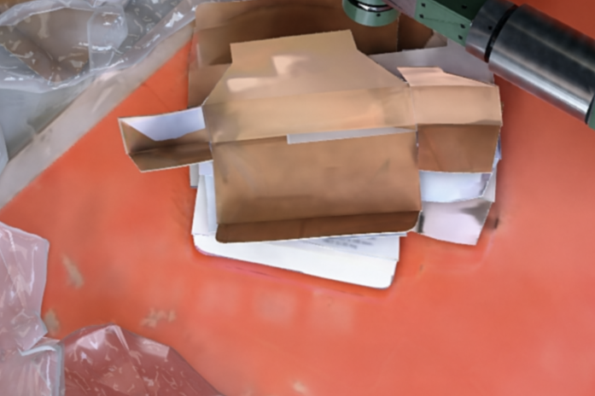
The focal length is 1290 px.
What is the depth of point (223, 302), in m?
1.381
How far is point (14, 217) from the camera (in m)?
1.429
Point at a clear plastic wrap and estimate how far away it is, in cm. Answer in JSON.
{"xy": [9, 43], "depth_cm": 138.0}
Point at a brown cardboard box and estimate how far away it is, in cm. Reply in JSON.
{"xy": [258, 97], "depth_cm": 130.5}
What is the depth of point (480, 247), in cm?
131.6
